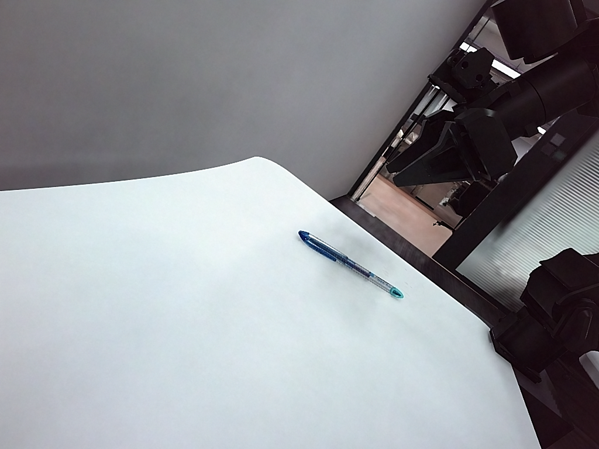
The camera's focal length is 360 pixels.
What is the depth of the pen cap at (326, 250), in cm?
41.9
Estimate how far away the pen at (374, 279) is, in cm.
44.6
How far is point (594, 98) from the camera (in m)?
0.352
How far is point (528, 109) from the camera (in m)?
0.352
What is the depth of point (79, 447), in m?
0.139
